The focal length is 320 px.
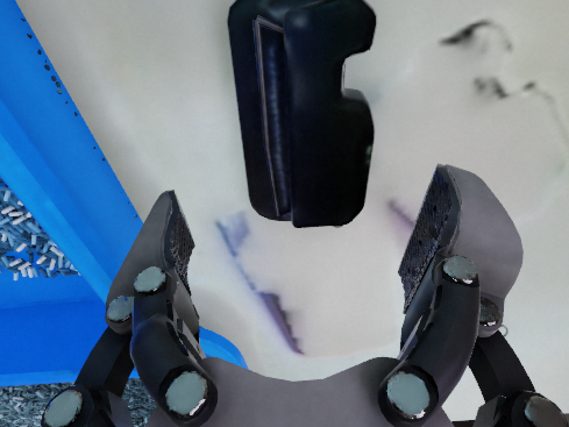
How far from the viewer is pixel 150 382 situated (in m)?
0.065

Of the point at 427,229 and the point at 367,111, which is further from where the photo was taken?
the point at 367,111

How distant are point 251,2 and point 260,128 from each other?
4.9 cm

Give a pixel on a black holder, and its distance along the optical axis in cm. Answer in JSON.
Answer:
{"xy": [286, 121], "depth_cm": 14.4}

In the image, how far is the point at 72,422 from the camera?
0.074m

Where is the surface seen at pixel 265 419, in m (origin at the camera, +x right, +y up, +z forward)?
(-0.003, -0.041, 0.066)

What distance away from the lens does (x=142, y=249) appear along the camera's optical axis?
10.5 centimetres

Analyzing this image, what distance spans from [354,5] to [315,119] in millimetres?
43

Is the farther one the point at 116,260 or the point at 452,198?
the point at 116,260

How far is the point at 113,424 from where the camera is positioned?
2.98 inches

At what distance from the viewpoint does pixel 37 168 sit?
0.118 m

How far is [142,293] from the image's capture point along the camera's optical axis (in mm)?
85

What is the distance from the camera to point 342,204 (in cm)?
16.1

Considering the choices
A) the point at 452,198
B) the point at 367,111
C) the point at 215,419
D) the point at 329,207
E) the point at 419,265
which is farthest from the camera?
the point at 329,207

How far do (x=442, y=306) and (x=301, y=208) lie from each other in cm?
9.8

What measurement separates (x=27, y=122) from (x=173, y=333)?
4.50 inches

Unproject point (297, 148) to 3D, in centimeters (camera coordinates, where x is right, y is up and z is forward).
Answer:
(0.6, 3.0, 14.4)

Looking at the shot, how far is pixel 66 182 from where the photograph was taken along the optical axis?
146 millimetres
